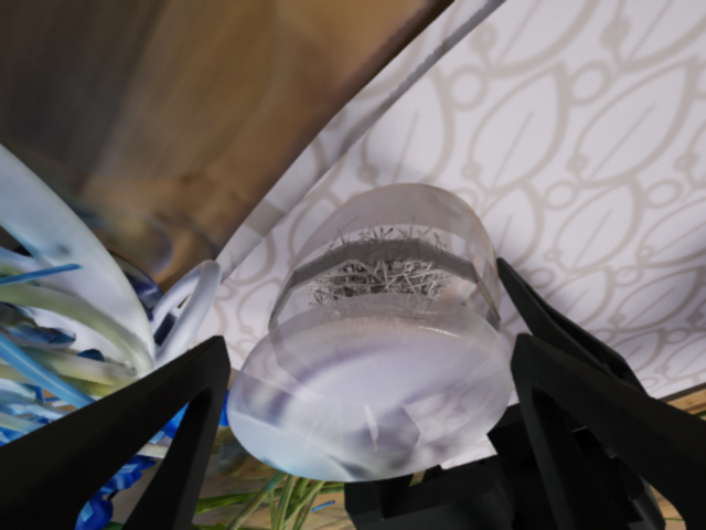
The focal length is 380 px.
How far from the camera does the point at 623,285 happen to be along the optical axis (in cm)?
18.9

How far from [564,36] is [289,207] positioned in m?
0.116

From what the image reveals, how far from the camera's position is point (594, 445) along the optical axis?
173 mm

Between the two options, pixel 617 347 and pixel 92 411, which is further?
pixel 617 347

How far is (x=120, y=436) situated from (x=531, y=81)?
0.151 metres

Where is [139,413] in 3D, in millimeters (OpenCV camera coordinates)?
(-42, 29, 75)

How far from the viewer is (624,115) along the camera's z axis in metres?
0.136

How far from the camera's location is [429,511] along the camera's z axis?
157mm

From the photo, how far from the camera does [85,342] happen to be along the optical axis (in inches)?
5.42

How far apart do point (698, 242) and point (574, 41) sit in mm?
115

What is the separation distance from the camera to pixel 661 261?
178 mm

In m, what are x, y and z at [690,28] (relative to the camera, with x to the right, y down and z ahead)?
(0.105, -0.074, 0.118)

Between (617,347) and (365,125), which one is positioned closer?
(365,125)

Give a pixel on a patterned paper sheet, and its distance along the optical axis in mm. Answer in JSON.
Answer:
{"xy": [445, 39], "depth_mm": 125}

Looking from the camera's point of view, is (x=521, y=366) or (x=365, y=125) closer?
(x=521, y=366)

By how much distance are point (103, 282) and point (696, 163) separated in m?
0.216

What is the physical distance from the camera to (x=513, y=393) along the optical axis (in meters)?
0.253

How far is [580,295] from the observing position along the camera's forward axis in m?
0.194
